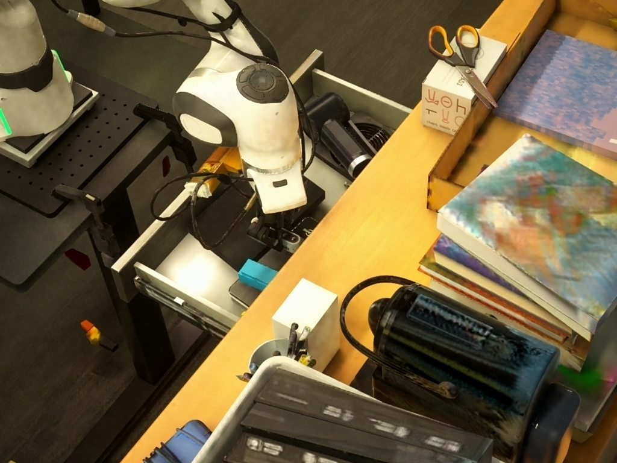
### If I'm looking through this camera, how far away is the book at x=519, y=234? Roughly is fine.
1.3 m

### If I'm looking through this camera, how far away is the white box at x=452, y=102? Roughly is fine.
1.7 m

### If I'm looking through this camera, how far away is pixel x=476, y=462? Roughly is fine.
1.2 m

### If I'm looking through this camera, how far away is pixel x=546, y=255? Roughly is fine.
1.3 m

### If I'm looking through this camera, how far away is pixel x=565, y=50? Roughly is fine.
1.8 m

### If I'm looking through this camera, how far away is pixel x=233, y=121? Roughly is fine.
1.5 m

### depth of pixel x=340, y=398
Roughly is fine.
1.3 m

